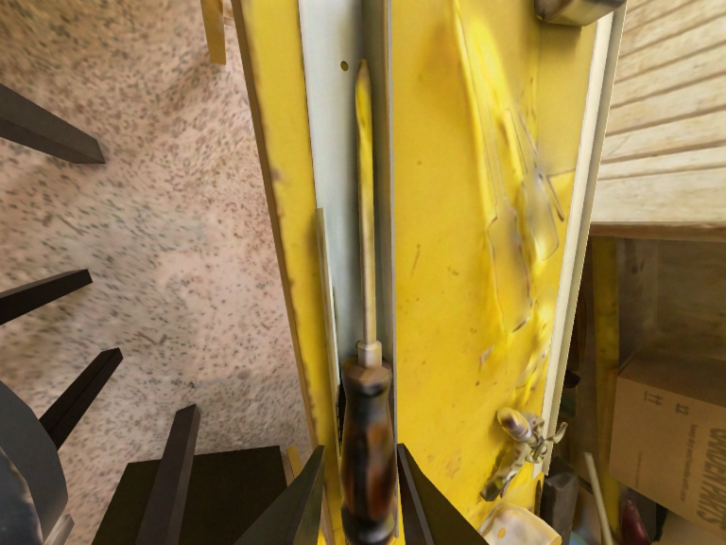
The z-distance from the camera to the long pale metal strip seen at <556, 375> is 33.1 centimetres.
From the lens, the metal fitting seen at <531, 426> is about 27.2 centimetres away.
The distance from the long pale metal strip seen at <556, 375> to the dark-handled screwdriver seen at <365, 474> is 34.0 centimetres.
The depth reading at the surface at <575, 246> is 28.2 centimetres.
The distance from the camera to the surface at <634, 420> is 69.0 centimetres.
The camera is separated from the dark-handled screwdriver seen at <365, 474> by 13.4 centimetres.
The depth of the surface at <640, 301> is 81.4 centimetres.
